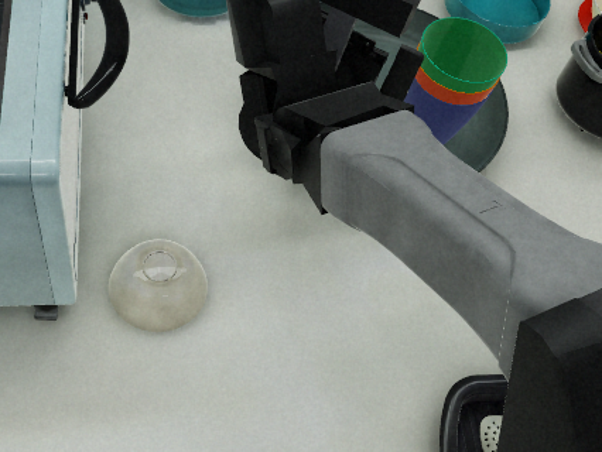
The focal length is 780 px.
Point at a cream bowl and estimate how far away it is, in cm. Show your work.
Pixel: (166, 273)
Edge pixels: (124, 320), (192, 252)
Size in pixels = √((192 − 124)² + (320 − 252)²) = 96 px
True size ≈ 7.7 cm
Depth = focal length × true size ÷ size in pixels = 780 × 7.7 ÷ 96 = 62.6 cm
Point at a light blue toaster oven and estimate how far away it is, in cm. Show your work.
Pixel: (6, 252)
Edge pixels: (4, 8), (4, 306)
Size in pixels = 306 − 8 = 298 px
True size ≈ 21.9 cm
Depth = focal length × true size ÷ size in pixels = 780 × 21.9 ÷ 298 = 57.3 cm
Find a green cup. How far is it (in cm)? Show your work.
Pixel: (472, 54)
Edge pixels: (422, 35), (501, 74)
Size in pixels = √((501 − 422)² + (74 − 35)²) = 88 px
True size ≈ 7.7 cm
Depth = focal length × true size ÷ size in pixels = 780 × 7.7 ÷ 88 = 68.2 cm
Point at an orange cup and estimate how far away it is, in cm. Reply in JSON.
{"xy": [450, 93], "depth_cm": 67.7}
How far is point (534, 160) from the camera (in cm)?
77.6
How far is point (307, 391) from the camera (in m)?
0.622
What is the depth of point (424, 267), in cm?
40.9
